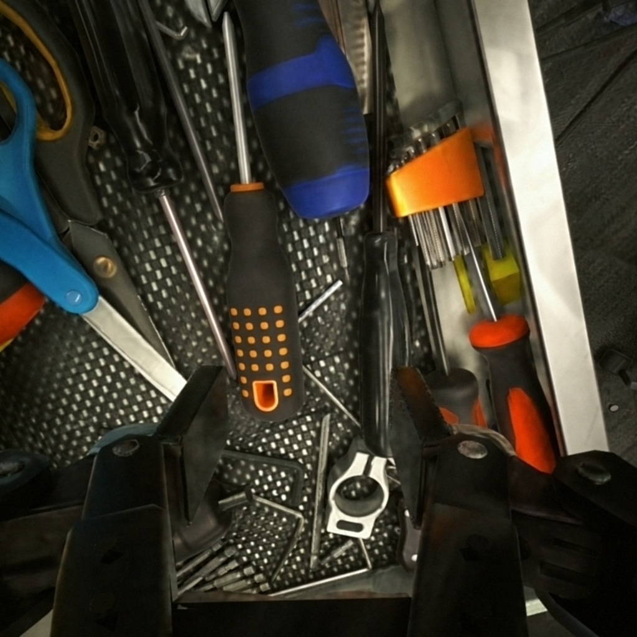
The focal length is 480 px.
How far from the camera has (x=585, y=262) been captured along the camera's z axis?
99.2cm

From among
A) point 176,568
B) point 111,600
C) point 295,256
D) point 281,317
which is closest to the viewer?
point 111,600

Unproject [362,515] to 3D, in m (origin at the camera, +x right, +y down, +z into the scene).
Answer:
(0.023, 0.102, 0.251)

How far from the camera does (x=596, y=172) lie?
93.7 centimetres

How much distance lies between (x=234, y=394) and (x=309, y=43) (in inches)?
6.24

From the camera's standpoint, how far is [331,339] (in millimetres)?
235

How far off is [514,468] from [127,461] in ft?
0.228

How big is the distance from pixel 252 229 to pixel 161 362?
3.16 inches

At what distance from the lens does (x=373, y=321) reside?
0.689ft

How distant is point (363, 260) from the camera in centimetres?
22.3

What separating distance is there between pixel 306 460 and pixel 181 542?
7.2cm

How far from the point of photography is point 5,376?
238 millimetres

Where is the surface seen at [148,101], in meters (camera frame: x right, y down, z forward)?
(-0.064, -0.082, 0.182)

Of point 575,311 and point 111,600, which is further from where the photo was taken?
point 575,311

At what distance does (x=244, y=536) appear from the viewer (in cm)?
27.1

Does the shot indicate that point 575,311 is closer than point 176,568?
Yes

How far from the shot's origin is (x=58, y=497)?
81mm
